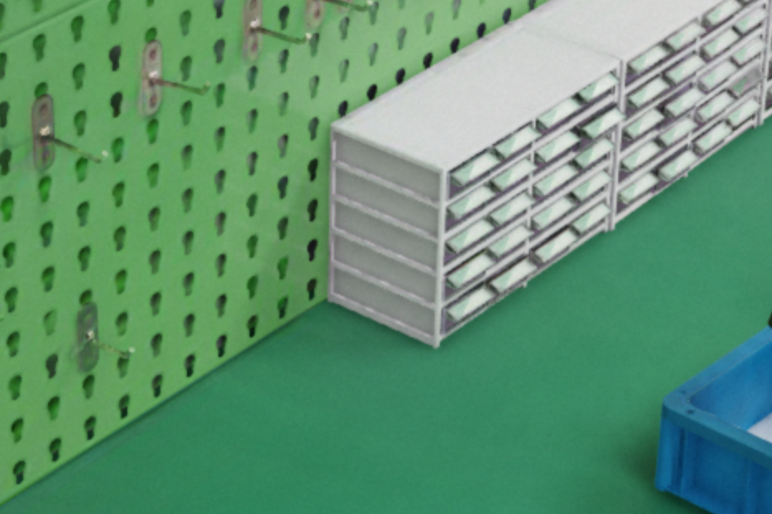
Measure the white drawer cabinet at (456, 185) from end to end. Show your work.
True span ~ 39.5 cm
Endpoints: (329, 273), (619, 74)
Apparent span = sqrt((619 - 329)**2 + (273 - 74)**2) = 352 px
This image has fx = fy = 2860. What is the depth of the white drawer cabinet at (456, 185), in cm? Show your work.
Depth = focal length * true span / apparent span = 2860 * 39.5 / 352 = 320.9 cm
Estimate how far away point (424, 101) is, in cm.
310.8
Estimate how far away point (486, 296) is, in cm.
311.5
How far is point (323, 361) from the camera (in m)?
3.064
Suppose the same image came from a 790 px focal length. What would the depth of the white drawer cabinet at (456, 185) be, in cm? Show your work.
Depth = focal length * true span / apparent span = 790 * 39.5 / 352 = 88.7 cm
